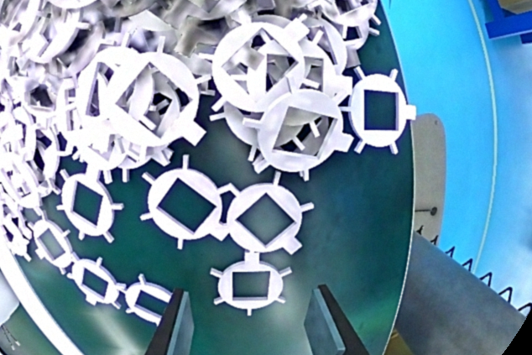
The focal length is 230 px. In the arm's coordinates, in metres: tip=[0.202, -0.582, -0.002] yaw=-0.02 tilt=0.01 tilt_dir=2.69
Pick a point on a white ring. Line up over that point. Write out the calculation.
White ring: pixel (247, 304)
Spot straight below the gripper: (249, 280)
Gap right in the image ≈ -0.002 m
Gap up in the image ≈ -0.017 m
Image right, in the arm's axes = (cos(yaw), sin(yaw)) = (cos(-0.02), sin(-0.02)) = (1.000, -0.020)
Image up, in the arm's axes = (-sin(yaw), cos(yaw)) = (0.020, 1.000)
Move = gap right × image right + gap up × image up = -0.002 × (1.000, -0.020) + (-0.017) × (0.020, 1.000) = (-0.002, -0.017) m
Goal = tip + move = (0.202, -0.582) + (-0.002, -0.017) = (0.200, -0.599) m
Length of the move = √((-0.002)² + (-0.017)²) = 0.017 m
Already lined up (within 0.02 m)? 0.017 < 0.02, so yes
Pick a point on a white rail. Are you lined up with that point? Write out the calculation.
White rail: pixel (69, 350)
Spot straight below the gripper: (249, 280)
Gap right in the image ≈ -0.200 m
Gap up in the image ≈ -0.159 m
Image right, in the arm's axes = (cos(yaw), sin(yaw)) = (cos(-0.02), sin(-0.02)) = (1.000, -0.020)
Image up, in the arm's axes = (-sin(yaw), cos(yaw)) = (0.020, 1.000)
Move = gap right × image right + gap up × image up = -0.200 × (1.000, -0.020) + (-0.159) × (0.020, 1.000) = (-0.203, -0.155) m
Goal = tip + move = (0.202, -0.582) + (-0.203, -0.155) = (-0.001, -0.737) m
Length of the move = √((-0.203)² + (-0.155)²) = 0.255 m
Lined up (within 0.02 m)? 0.255 ≥ 0.02, so no
